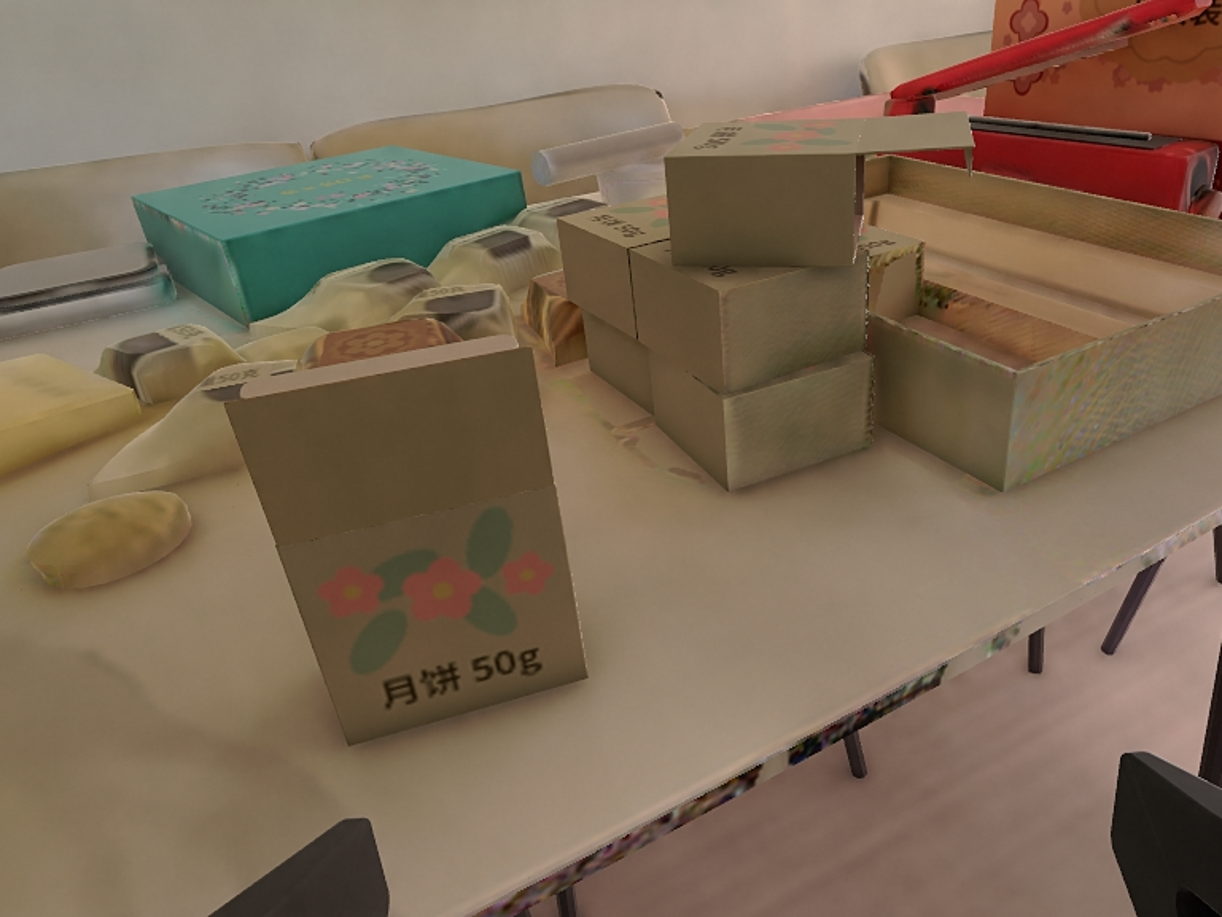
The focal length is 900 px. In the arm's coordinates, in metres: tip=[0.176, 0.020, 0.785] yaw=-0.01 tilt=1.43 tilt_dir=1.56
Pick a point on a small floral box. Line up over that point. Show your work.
Small floral box: at (357, 472)
Going straight down, the gripper lands: below the picture
Gap right in the picture ~ -0.109 m
Gap up in the picture ~ 0.160 m
Picture right, in the arm's axes = (cos(yaw), sin(yaw)) = (cos(-0.01), sin(-0.01)) = (1.000, -0.010)
Picture up, in the arm's axes = (-sin(yaw), cos(yaw)) = (0.010, 1.000)
Move = gap right * picture right + gap up * picture up = -0.109 * (1.000, -0.010) + 0.160 * (0.010, 1.000) = (-0.107, 0.161) m
New position = tip + move = (0.176, 0.020) + (-0.107, 0.161) = (0.069, 0.181) m
Length of the move = sqrt((-0.107)**2 + 0.161**2) = 0.193 m
Lined up already (within 0.02 m)? 0.193 >= 0.02, so no
